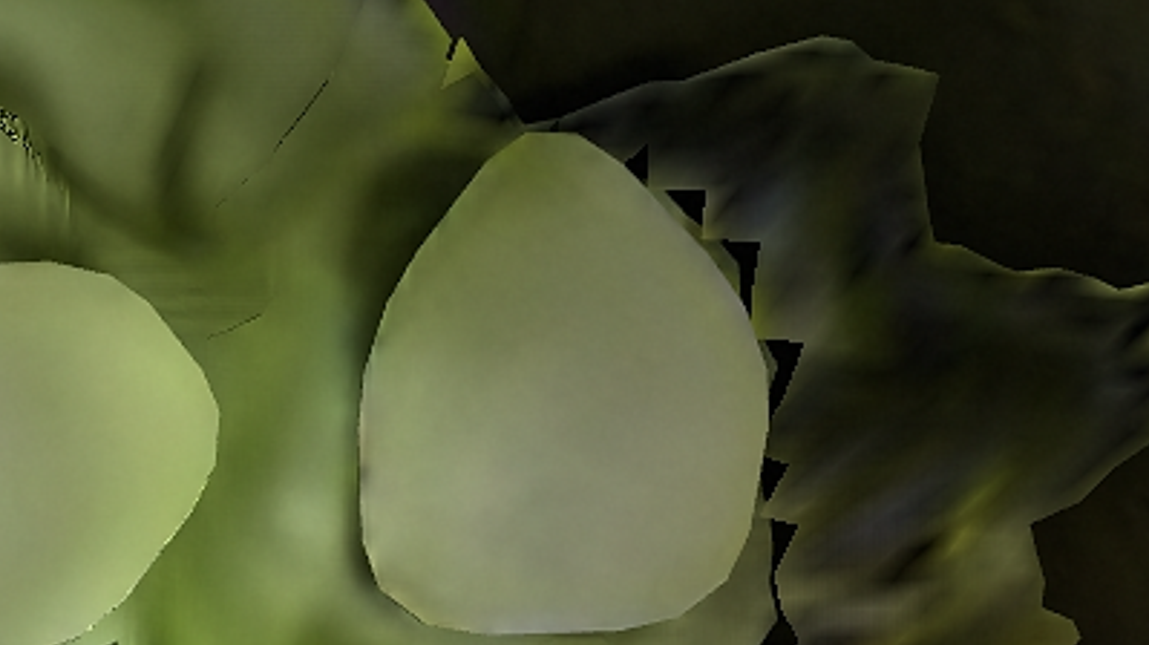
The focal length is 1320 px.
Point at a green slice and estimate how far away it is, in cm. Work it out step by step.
Position in the image: (597, 372)
Endpoints: (562, 132), (562, 632)
Size in pixels = 632 − 132 = 500 px
Actual size ≈ 4.1 cm
Depth = focal length × actual size ÷ size in pixels = 1320 × 4.1 ÷ 500 = 10.8 cm
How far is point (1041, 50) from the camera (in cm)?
10.6
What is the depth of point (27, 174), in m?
0.102
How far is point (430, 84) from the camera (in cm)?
11.6
